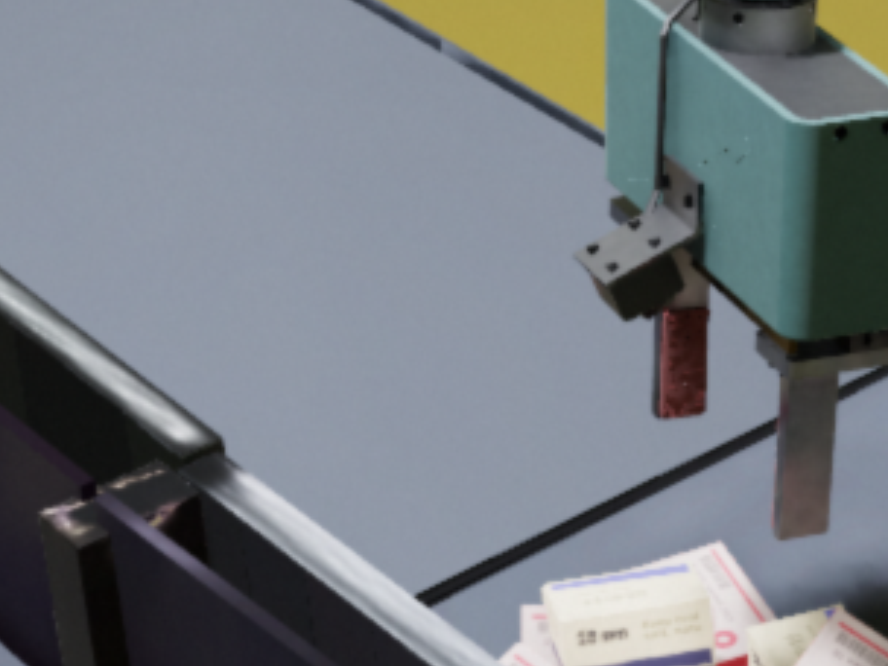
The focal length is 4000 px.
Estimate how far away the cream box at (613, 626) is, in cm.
140.7
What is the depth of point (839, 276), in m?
1.233
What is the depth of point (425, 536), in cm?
153.9
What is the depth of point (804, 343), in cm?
125.8
